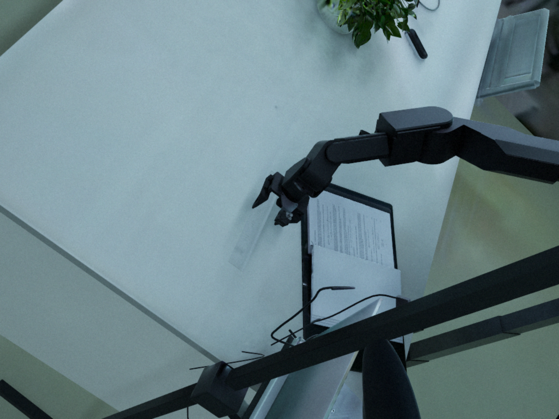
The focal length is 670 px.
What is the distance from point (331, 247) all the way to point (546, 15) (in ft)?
5.264

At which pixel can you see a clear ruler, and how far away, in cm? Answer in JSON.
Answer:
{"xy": [239, 251], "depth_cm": 153.5}

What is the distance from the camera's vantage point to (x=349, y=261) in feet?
5.569

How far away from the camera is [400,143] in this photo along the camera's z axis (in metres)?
1.480

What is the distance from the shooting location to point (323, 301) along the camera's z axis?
5.272 feet

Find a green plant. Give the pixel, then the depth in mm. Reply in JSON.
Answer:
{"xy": [350, 11], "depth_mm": 1942}

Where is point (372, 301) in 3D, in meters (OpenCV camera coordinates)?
(0.235, 0.233, 1.699)

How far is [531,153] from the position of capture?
1.469 metres

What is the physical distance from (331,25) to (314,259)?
81.7 cm

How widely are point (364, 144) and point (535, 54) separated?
4.539 ft

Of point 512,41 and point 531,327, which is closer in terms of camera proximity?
point 531,327

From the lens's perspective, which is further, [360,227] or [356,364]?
[360,227]

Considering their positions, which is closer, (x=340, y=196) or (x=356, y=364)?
(x=356, y=364)

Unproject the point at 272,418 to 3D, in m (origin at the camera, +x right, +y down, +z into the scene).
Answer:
(-0.013, 0.376, 1.206)

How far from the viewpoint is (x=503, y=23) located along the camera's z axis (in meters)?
2.792

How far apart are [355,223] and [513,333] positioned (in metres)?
0.492

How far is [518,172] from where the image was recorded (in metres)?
1.494

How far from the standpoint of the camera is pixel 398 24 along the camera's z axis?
2005 millimetres

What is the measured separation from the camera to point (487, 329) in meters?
1.736
